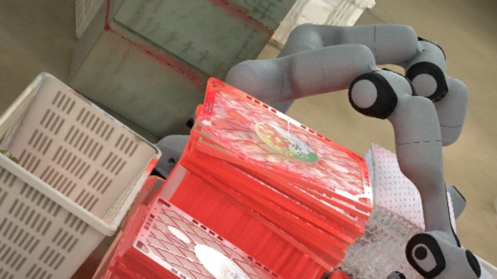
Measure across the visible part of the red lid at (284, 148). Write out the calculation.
Actual span ≈ 42.8 cm
Edge pixels: (203, 104), (372, 196)
Apparent span = √((372 − 203)² + (196 − 104)²) = 192 px
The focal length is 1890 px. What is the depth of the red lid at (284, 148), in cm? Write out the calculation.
Distance = focal length × actual span ÷ apparent span = 1890 × 42.8 ÷ 192 = 421.3 cm
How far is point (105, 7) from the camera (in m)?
5.392
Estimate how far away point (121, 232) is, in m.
4.407
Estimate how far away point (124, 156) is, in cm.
452.9
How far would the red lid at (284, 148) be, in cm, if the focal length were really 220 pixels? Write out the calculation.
Distance = focal length × actual span ÷ apparent span = 220 × 42.8 ÷ 192 = 49.0 cm
